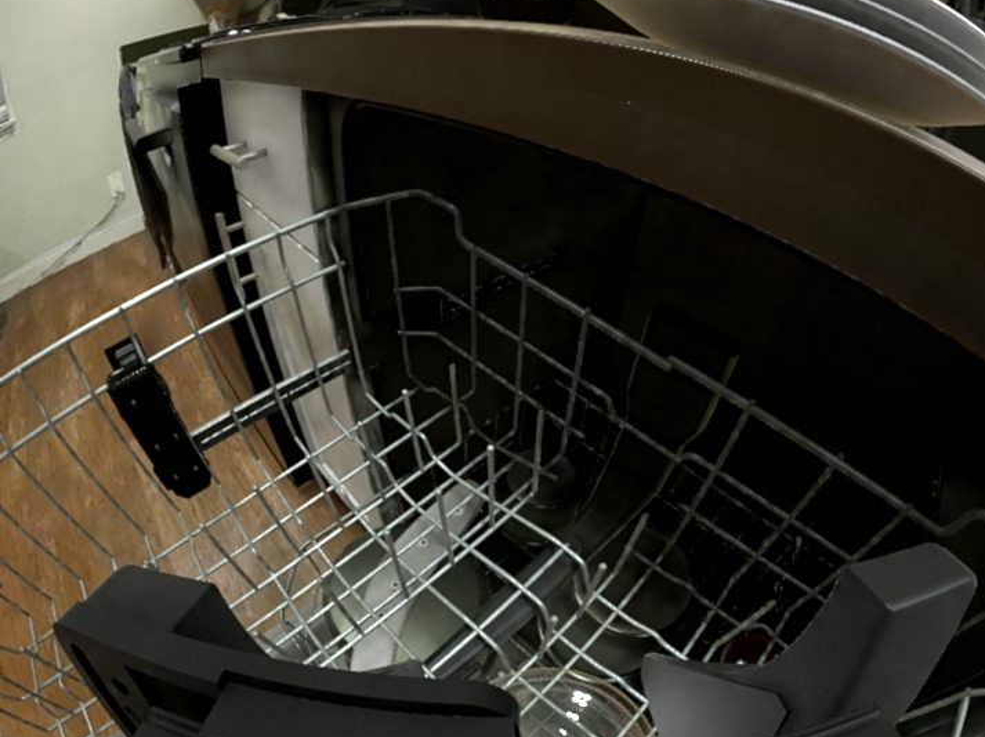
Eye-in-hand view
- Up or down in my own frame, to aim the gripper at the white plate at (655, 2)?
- up
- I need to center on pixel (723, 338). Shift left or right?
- right
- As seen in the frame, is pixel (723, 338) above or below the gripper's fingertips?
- above
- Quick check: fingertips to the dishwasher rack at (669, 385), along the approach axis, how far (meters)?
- 0.171 metres
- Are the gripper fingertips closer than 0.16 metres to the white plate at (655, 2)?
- no
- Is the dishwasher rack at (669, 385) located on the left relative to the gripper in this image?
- no
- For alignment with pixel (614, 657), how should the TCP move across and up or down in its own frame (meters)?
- right by 0.101 metres, down by 0.317 metres
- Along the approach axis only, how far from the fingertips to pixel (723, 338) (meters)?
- 0.153 metres
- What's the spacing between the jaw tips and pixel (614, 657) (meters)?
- 0.434 metres
